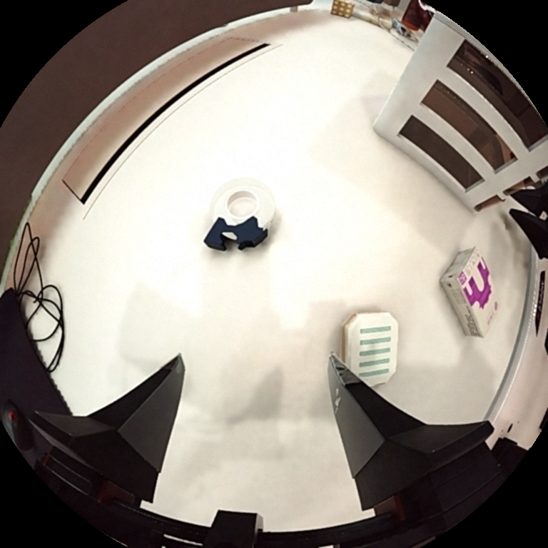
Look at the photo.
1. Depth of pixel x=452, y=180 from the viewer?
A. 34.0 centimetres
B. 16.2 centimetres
B.
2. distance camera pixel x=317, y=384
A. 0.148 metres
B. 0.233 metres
A.
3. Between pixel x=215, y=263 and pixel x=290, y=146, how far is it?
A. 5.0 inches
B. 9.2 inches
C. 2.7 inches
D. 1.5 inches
A.
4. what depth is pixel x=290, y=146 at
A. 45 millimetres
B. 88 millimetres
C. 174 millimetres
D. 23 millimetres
C.
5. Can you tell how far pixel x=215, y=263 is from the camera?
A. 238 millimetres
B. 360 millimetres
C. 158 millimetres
C.
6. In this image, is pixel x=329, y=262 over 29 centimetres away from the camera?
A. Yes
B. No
B.
